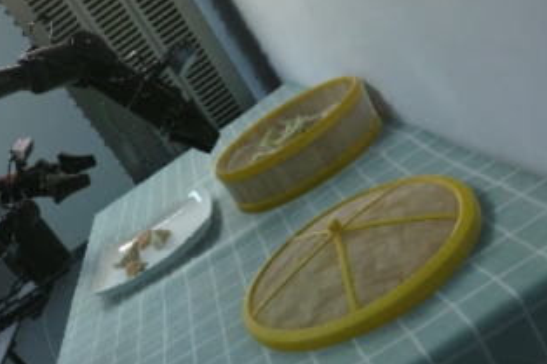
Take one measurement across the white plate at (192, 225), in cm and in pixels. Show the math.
True span ≈ 23.9 cm
Opposite edges: (92, 284), (212, 207)
Span in the image = √((212 − 92)² + (284 − 207)²) = 143 px
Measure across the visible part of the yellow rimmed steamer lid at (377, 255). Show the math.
True span ≈ 24.8 cm
Opposite edges: (243, 323), (478, 205)
Span in the image = √((478 − 243)² + (323 − 205)²) = 263 px
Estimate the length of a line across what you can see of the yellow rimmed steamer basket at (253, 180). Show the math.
True span ≈ 24.2 cm
Opposite edges: (229, 193), (369, 99)
Span in the image = √((369 − 229)² + (193 − 99)²) = 169 px
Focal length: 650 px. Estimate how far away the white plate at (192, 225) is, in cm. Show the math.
Distance = focal length × true span ÷ span in the image = 650 × 23.9 ÷ 143 = 108.6 cm
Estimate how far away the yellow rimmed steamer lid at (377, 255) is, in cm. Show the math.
Distance = focal length × true span ÷ span in the image = 650 × 24.8 ÷ 263 = 61.3 cm
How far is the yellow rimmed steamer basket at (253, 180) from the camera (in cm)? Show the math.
Distance = focal length × true span ÷ span in the image = 650 × 24.2 ÷ 169 = 93.1 cm
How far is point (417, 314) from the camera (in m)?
0.534
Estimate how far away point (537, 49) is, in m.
0.470
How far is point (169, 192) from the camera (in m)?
1.394
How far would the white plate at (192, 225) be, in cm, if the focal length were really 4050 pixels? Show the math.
Distance = focal length × true span ÷ span in the image = 4050 × 23.9 ÷ 143 = 676.9 cm
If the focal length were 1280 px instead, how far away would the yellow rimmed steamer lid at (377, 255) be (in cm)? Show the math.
Distance = focal length × true span ÷ span in the image = 1280 × 24.8 ÷ 263 = 120.7 cm
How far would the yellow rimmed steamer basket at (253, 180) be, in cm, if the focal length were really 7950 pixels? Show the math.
Distance = focal length × true span ÷ span in the image = 7950 × 24.2 ÷ 169 = 1138.4 cm
